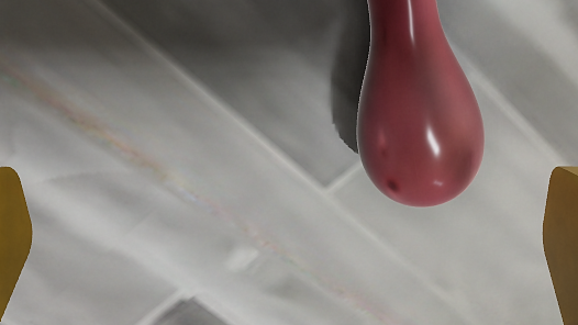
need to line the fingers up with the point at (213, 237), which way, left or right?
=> left
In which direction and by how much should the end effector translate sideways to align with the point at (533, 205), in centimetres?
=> right: 7.3 centimetres
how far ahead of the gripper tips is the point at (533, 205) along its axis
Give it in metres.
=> approx. 0.107 metres
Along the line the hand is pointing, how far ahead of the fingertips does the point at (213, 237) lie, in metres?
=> approx. 0.111 metres
